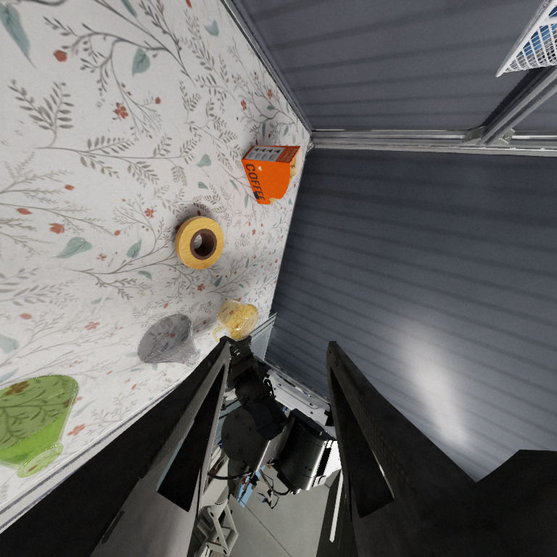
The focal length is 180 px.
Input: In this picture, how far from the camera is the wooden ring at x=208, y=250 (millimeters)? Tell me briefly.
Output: Along the camera's viewing axis, the wooden ring at x=208, y=250 is 357 mm out.
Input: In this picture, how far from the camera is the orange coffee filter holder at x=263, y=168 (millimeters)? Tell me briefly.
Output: Along the camera's viewing axis, the orange coffee filter holder at x=263, y=168 is 365 mm out.
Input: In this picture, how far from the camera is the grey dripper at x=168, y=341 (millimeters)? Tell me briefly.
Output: Along the camera's viewing axis, the grey dripper at x=168, y=341 is 330 mm out.
